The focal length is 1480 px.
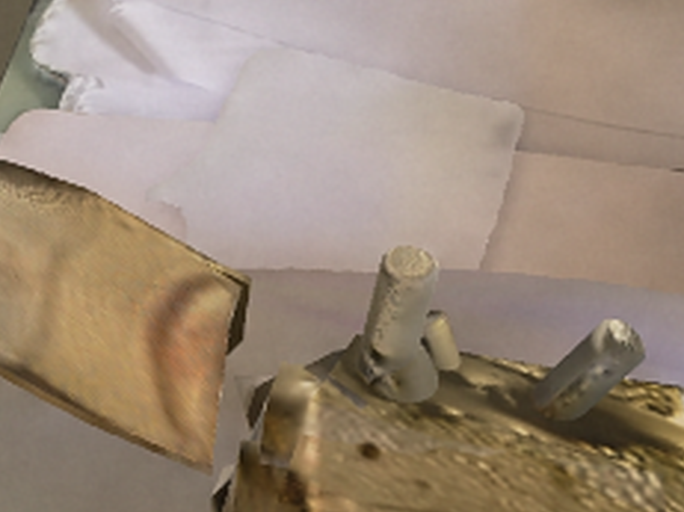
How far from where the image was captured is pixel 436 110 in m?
0.712

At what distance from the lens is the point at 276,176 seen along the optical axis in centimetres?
65.7

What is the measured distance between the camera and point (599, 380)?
0.300m

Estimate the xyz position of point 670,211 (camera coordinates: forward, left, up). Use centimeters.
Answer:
(67.2, -14.3, 1.9)

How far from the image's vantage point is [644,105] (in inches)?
28.96

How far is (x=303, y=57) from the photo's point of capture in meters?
0.727

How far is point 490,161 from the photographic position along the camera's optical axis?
0.679 metres

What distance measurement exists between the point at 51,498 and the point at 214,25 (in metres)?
0.379

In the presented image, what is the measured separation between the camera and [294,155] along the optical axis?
2.200 ft

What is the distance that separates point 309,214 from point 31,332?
14.99 inches

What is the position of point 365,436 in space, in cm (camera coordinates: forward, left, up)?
(29.8, -0.5, -3.6)

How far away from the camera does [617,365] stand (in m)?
0.297

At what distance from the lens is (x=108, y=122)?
681mm

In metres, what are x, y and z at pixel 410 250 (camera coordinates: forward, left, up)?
(0.294, -0.013, 0.001)
